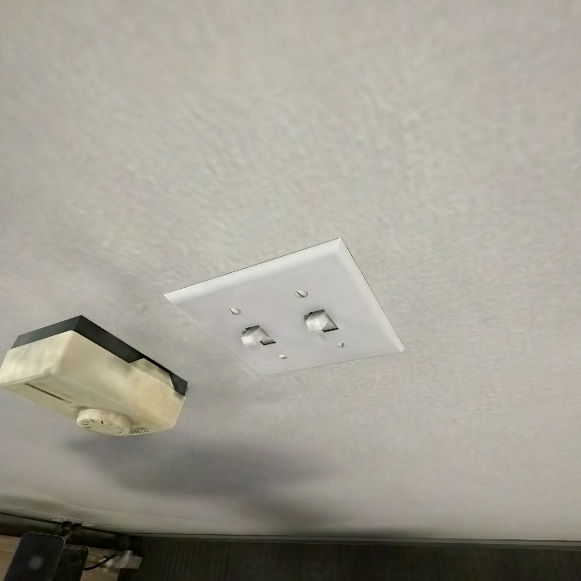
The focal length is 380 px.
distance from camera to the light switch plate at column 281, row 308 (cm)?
22.8 cm.
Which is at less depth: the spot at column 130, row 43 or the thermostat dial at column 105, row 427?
The spot at column 130, row 43.
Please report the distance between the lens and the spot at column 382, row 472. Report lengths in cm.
52.2 cm.
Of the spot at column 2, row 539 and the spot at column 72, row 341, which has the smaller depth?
The spot at column 72, row 341.
